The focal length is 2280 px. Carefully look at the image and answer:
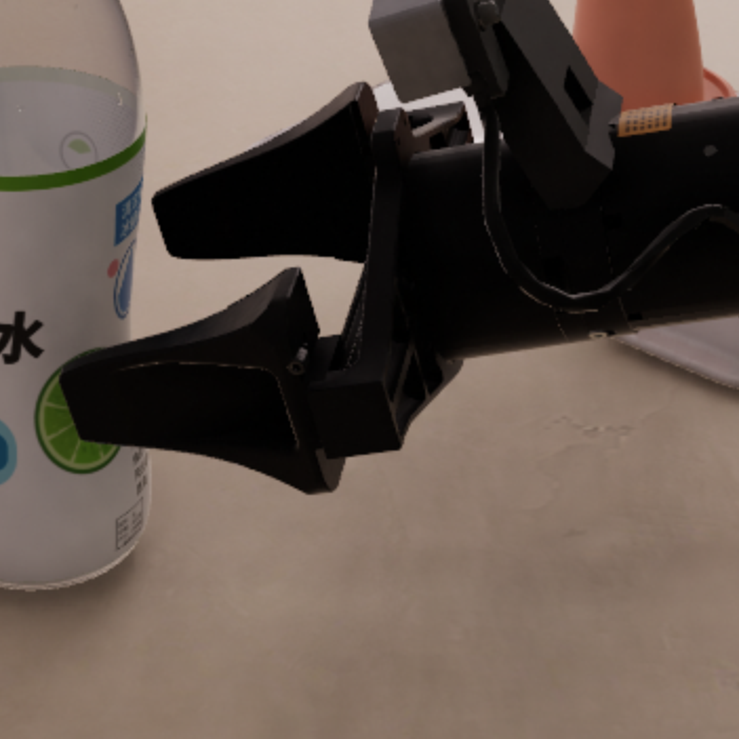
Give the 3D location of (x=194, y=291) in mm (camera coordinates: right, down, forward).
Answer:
(-62, -28, 809)

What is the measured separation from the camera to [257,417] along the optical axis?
585mm

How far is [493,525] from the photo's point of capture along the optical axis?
69.5 centimetres

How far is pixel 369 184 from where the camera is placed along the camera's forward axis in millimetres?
667

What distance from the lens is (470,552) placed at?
2.238 feet

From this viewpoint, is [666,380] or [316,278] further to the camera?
[316,278]

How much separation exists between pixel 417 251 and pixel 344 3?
1.543 feet

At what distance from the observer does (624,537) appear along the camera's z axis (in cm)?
69.2

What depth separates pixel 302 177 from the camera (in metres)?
0.67

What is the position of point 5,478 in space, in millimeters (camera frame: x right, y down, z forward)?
(-101, 30, 633)

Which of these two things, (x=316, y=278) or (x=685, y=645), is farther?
(x=316, y=278)

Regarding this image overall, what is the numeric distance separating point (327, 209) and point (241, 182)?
0.03 m

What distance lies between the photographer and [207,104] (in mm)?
942

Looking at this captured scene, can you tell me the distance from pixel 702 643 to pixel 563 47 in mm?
176

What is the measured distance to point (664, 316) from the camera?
23.28 inches

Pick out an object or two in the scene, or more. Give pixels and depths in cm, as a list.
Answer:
- clear bottle [34,53]: 57.1 cm

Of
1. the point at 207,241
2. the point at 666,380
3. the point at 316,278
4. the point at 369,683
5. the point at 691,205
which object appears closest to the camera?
the point at 691,205

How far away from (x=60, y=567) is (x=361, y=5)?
0.46 metres
